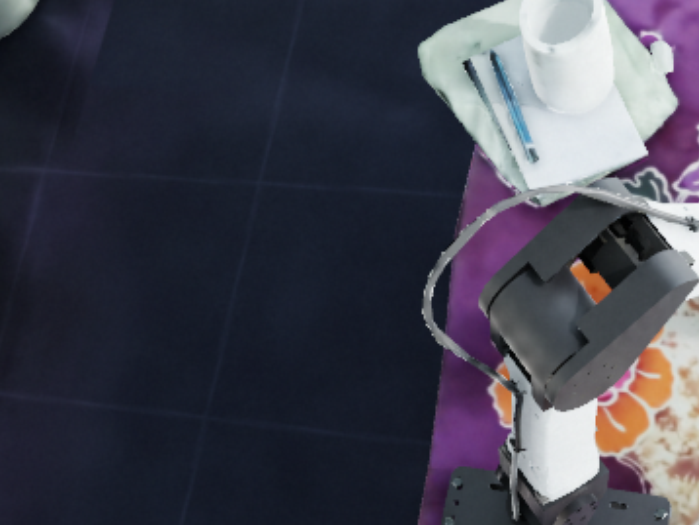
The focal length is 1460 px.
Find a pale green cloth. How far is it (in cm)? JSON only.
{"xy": [442, 73], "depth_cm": 148.4}
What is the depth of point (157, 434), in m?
2.323
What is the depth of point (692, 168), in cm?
138.9
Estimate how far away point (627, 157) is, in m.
1.387
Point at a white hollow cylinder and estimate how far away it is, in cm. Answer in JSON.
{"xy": [547, 16], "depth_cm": 138.8}
